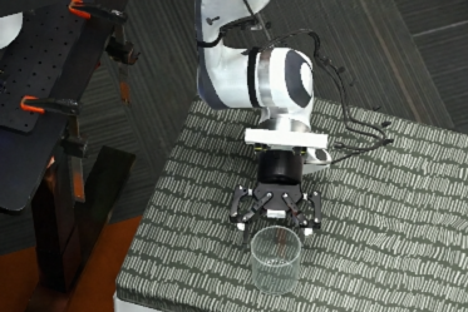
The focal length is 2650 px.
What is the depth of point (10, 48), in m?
4.37
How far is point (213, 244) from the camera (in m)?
4.38
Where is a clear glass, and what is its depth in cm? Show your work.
Pixel: (267, 261)
Endpoints: (276, 225), (276, 295)
Apparent size = 295 − 225 = 70 px
Actual size ≈ 11.5 cm
Depth = focal length × actual size / apparent size = 2650 × 11.5 / 70 = 435.4 cm
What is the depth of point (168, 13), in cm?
539.7
